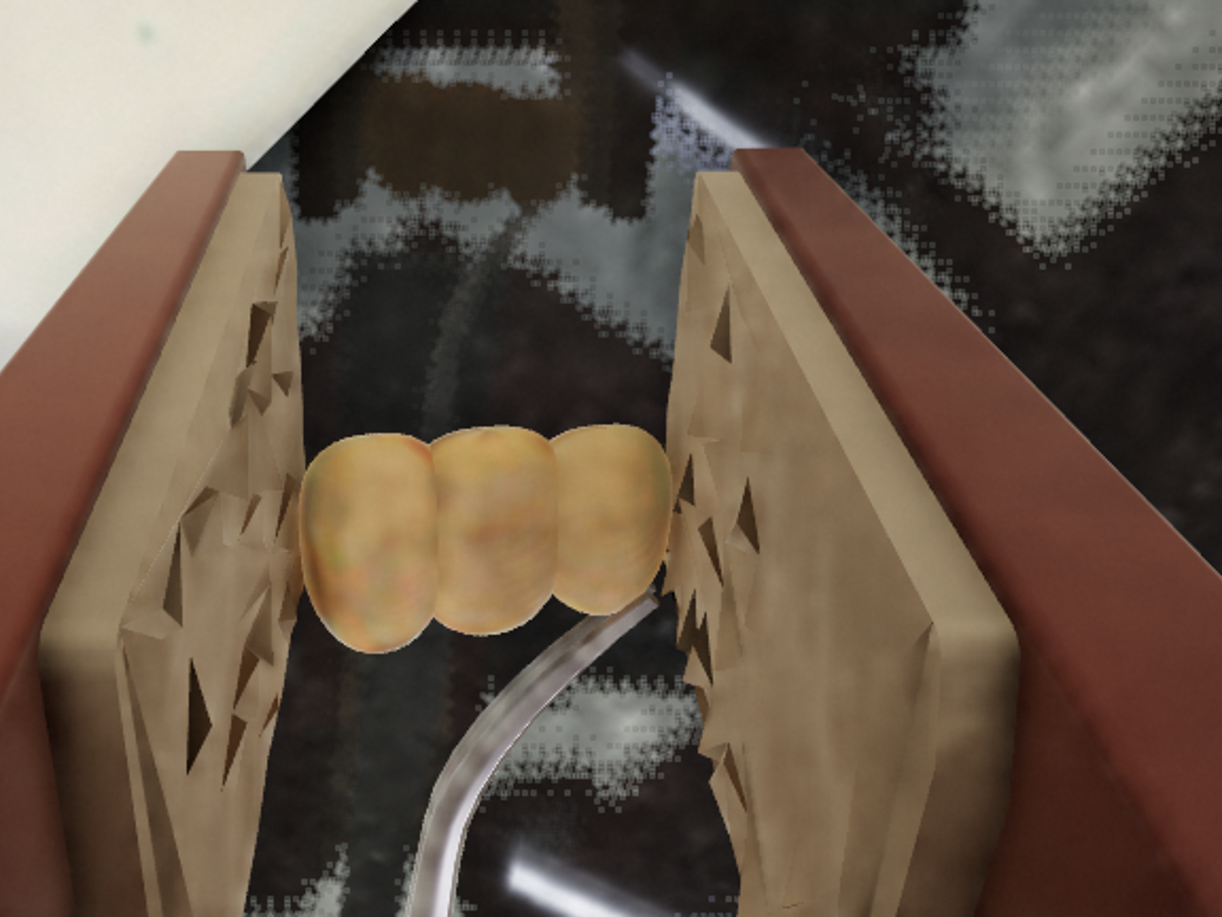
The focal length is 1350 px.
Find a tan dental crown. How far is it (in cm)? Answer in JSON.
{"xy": [455, 561], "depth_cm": 6.8}
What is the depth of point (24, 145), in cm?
8.3
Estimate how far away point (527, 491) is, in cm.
6.8
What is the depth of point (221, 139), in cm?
8.3
